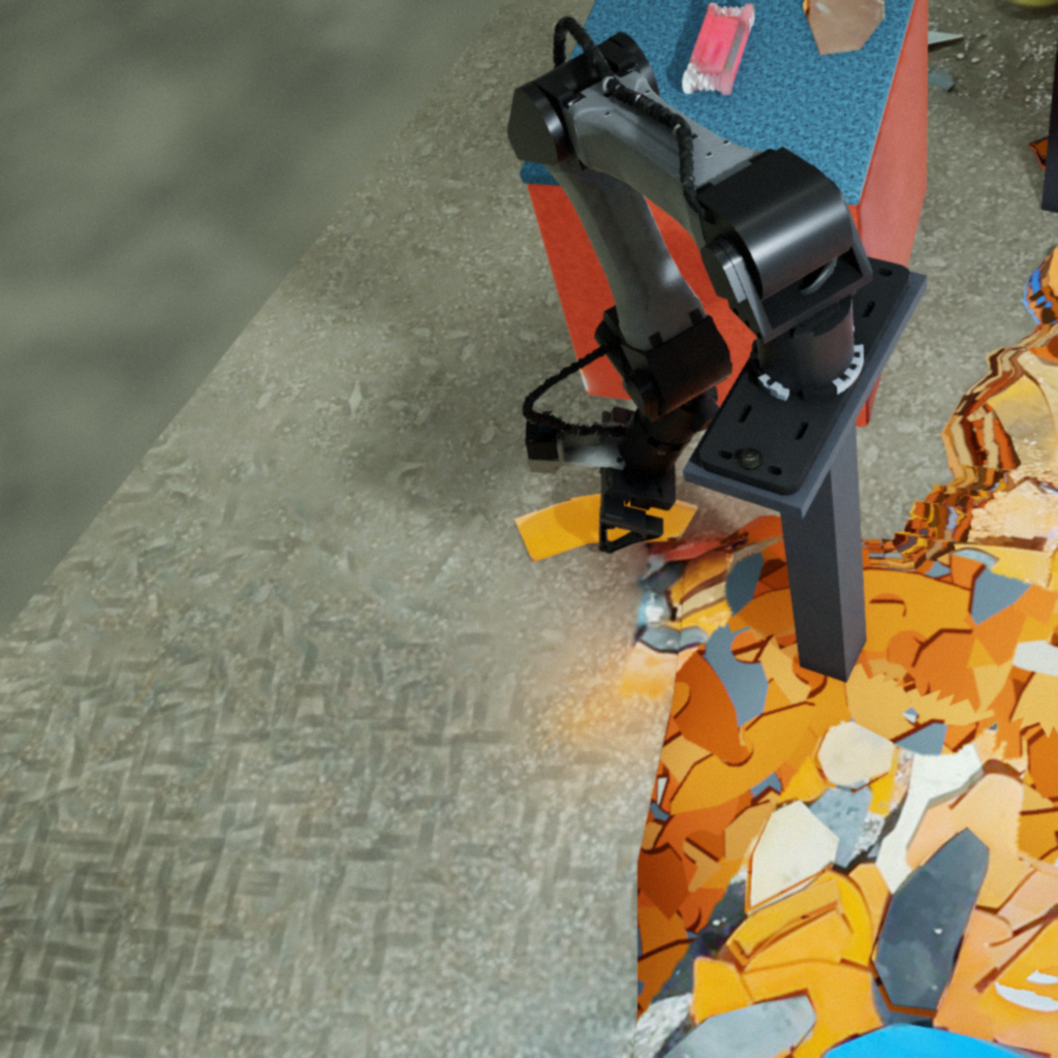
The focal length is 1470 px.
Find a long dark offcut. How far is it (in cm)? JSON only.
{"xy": [941, 909], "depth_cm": 115.1}
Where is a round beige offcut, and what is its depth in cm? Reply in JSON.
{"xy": [851, 754], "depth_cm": 124.1}
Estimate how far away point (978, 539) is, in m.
1.32
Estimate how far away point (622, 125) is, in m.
1.01
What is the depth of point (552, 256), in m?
1.39
